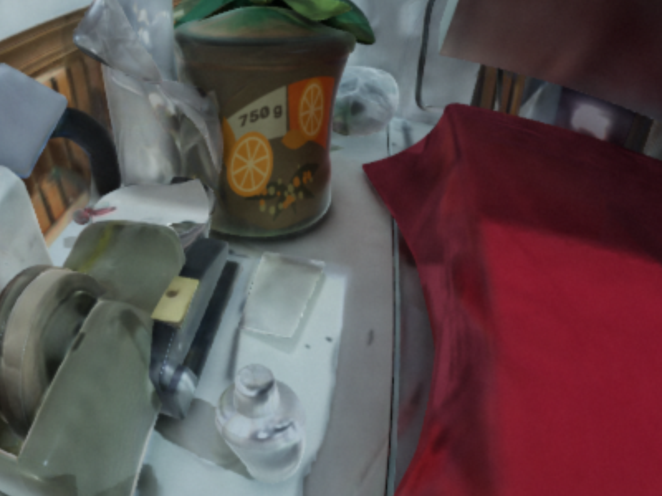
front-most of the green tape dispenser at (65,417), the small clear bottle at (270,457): the green tape dispenser
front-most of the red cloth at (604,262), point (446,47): the red cloth at (604,262)
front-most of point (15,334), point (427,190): point (15,334)
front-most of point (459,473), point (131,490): point (459,473)
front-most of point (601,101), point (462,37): point (462,37)
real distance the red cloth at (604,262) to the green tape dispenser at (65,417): 307 millimetres
